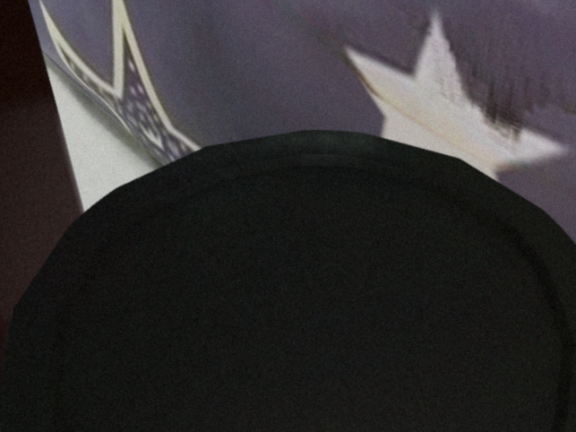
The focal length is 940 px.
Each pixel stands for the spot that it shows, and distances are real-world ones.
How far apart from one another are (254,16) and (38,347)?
0.21 meters

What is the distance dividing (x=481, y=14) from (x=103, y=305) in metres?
0.14

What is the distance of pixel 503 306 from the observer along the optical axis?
84 mm

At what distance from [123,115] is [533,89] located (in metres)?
0.27

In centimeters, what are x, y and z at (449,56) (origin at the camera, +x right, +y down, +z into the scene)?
(3.8, -3.7, 21.8)

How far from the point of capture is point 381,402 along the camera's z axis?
78 mm

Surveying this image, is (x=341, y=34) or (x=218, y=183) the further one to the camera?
(x=341, y=34)

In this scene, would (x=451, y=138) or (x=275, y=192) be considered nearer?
(x=275, y=192)

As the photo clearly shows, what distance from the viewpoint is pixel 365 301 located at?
86 millimetres

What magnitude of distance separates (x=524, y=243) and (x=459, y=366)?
16mm

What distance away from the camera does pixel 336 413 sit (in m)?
0.08

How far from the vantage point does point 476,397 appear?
78 mm

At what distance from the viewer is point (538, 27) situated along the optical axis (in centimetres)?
19.3

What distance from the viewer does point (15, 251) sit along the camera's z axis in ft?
0.46

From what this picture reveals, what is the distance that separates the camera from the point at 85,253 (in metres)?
0.09

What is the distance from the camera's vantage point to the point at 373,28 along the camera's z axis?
23.5 cm

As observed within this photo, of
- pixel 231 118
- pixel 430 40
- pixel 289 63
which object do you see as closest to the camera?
pixel 430 40

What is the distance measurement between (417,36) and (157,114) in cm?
19.8

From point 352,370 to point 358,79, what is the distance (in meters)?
0.18

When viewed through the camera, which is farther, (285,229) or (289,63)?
(289,63)

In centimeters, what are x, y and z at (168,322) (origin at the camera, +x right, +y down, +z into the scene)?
(-1.1, 1.0, 8.5)

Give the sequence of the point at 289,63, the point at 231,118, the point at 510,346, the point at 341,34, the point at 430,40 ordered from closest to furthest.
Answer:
the point at 510,346
the point at 430,40
the point at 341,34
the point at 289,63
the point at 231,118

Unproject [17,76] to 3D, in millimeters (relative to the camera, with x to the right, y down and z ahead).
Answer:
(-37, -19, 130)
